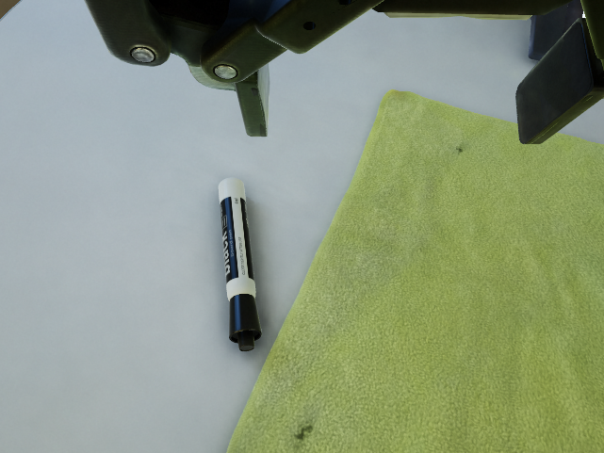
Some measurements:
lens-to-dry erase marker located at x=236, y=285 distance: 25.2 centimeters
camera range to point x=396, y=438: 22.3 centimeters
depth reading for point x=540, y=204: 34.0 centimeters
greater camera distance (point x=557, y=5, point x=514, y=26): point x=514, y=26
